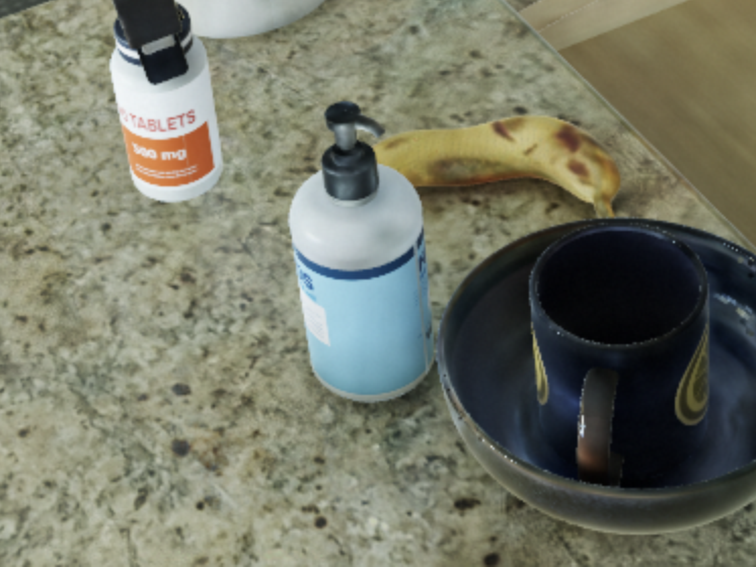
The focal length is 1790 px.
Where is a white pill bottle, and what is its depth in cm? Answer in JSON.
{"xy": [171, 136], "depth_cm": 93.5}
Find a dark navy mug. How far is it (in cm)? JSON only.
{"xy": [602, 393], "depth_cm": 81.4}
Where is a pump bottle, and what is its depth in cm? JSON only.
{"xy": [347, 345], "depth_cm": 92.3}
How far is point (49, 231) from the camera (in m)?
1.09
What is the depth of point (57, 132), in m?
1.17
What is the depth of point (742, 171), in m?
1.18
